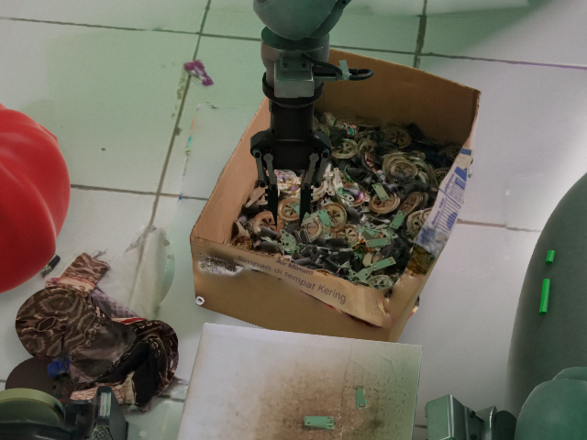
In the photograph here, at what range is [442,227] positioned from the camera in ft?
5.60

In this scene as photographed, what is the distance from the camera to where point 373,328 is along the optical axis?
1.65 metres

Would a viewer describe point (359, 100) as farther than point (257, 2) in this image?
Yes

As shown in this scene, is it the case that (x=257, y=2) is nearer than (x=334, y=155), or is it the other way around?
(x=257, y=2)

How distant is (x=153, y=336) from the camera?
169.0cm

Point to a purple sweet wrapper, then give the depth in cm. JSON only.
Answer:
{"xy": [198, 69], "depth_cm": 201.7}

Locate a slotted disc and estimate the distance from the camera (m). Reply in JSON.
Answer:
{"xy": [391, 171], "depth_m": 1.836}

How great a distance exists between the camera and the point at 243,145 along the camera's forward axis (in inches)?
69.84

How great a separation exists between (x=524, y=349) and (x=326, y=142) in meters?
0.38

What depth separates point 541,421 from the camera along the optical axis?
1075 millimetres

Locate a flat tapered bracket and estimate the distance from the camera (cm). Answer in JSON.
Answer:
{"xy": [285, 239], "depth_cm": 178.3}

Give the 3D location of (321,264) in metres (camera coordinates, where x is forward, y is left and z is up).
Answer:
(1.750, -0.033, -0.052)

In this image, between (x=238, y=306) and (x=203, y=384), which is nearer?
(x=203, y=384)

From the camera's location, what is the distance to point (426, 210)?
1.80m

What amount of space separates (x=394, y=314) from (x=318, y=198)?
246mm

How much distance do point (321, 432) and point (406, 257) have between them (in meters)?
0.34

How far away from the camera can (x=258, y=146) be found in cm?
169.5

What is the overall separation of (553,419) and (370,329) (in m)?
0.59

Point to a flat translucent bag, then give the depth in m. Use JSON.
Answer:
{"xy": [149, 288], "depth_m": 1.766}

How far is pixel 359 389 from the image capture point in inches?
60.33

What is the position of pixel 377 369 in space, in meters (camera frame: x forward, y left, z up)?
(1.548, -0.087, -0.155)
